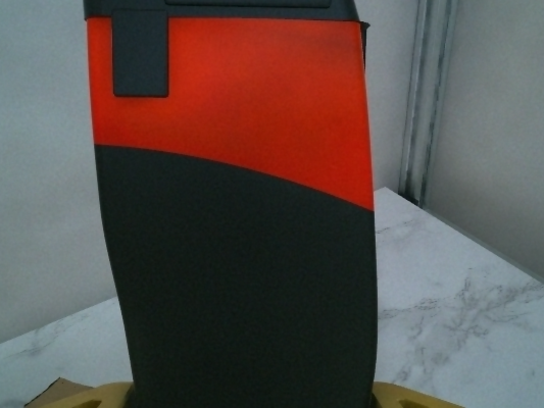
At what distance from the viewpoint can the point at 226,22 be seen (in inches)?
2.59

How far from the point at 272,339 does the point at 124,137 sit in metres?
0.04

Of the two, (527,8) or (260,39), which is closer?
(260,39)

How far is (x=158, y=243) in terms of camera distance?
0.07 meters

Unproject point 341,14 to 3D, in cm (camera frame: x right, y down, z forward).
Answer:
(0.9, -2.5, 6.6)

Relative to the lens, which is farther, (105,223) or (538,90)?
(538,90)

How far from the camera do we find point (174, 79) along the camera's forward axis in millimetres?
67

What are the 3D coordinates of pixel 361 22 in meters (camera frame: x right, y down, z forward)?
(0.012, -0.025, 0.068)

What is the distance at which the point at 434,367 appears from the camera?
0.43 meters

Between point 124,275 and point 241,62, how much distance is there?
0.111ft

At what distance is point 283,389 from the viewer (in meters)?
0.07

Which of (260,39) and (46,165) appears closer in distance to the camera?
(260,39)

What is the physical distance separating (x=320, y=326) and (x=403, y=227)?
0.55m

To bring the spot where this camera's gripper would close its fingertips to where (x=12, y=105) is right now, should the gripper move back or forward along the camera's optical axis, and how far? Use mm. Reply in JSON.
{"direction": "forward", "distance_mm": 303}

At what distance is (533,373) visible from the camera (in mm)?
424

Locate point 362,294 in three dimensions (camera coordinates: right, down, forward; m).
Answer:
(0.013, 0.013, 0.071)

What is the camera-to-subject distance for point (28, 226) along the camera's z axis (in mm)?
443

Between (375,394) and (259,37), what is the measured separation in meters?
0.06

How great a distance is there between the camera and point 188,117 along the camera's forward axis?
2.64 inches

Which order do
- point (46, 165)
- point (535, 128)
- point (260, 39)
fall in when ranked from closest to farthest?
point (260, 39) → point (46, 165) → point (535, 128)

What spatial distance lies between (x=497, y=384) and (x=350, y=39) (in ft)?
1.40

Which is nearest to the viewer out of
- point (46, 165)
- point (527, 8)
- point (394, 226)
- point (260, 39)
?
point (260, 39)

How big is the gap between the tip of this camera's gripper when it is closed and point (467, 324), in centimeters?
43.2

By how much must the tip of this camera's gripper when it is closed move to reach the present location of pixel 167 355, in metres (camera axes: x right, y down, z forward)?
(-0.011, -0.013, -0.017)

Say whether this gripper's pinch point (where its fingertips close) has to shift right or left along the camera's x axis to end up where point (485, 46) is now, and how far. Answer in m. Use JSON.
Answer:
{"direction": "right", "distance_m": 0.236}

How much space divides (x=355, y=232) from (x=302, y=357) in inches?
0.77

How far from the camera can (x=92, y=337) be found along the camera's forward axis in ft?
1.56
